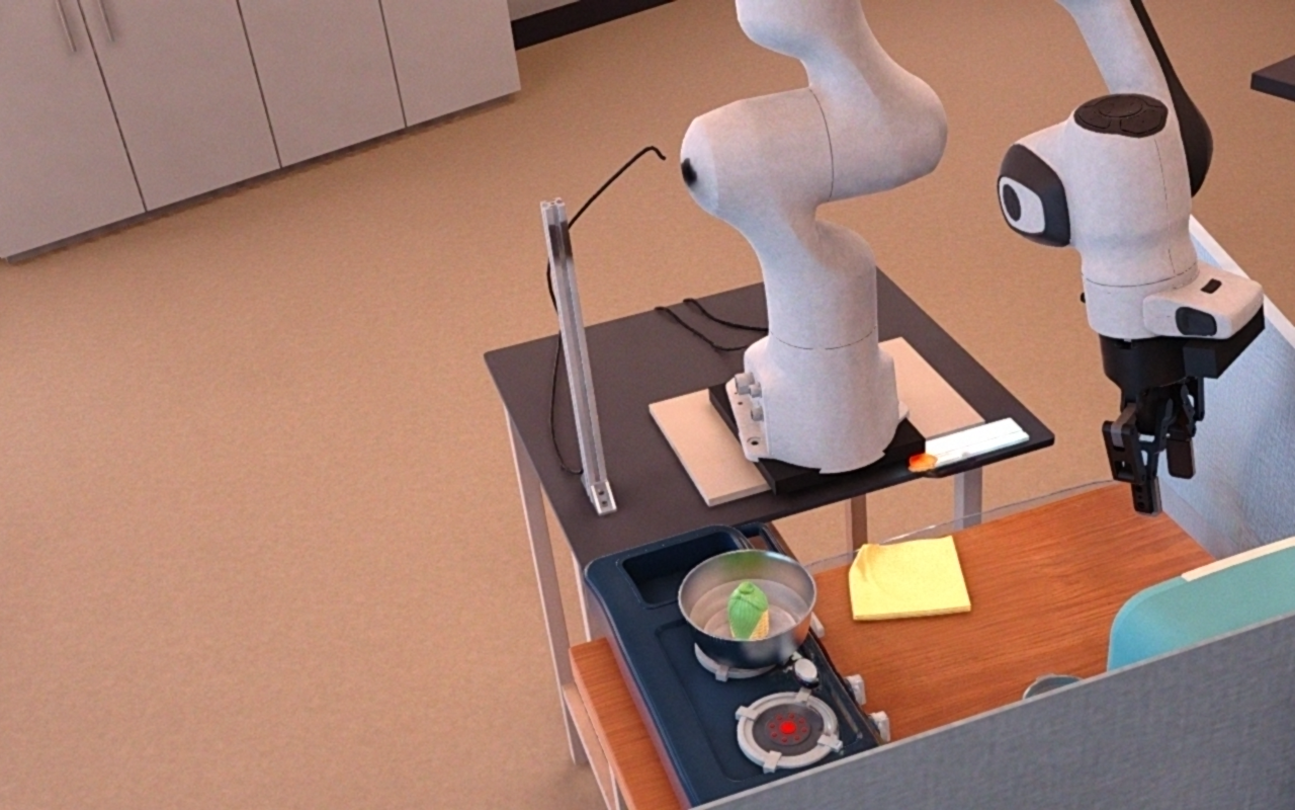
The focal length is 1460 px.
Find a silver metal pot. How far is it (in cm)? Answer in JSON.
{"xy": [786, 627], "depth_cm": 127.2}
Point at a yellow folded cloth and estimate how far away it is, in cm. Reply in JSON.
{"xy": [910, 587], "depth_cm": 136.4}
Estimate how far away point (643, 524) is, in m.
1.510
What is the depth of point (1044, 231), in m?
1.177
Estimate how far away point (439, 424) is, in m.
3.050
